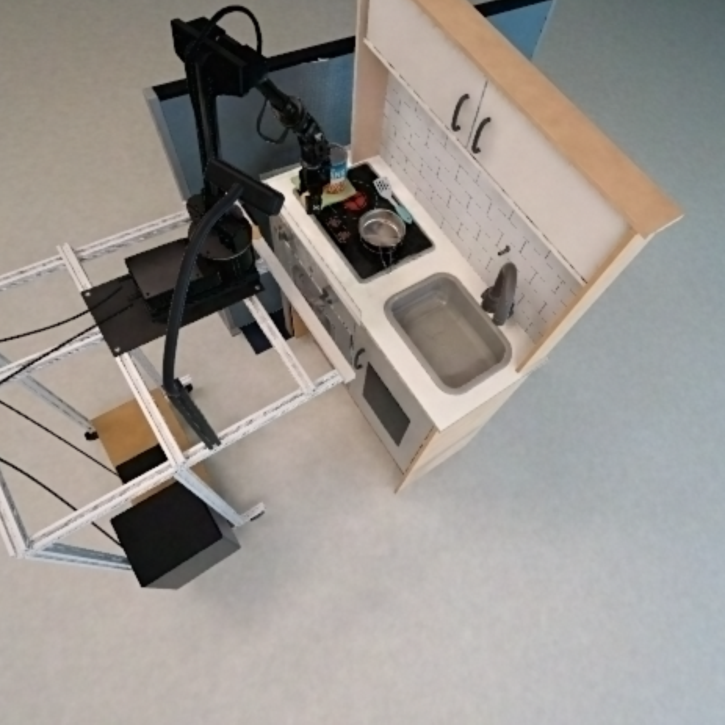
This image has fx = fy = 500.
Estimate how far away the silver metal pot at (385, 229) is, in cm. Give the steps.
Real size ≈ 9.7 cm
Edges: (358, 220), (400, 241)
Apparent size = √((400 - 358)² + (241 - 220)²) = 47 px
Distance from the camera = focal length · real size / apparent size = 500 · 9.7 / 47 = 103.2 cm
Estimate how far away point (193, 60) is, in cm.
57.3
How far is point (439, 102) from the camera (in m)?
0.806
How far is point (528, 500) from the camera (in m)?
1.566
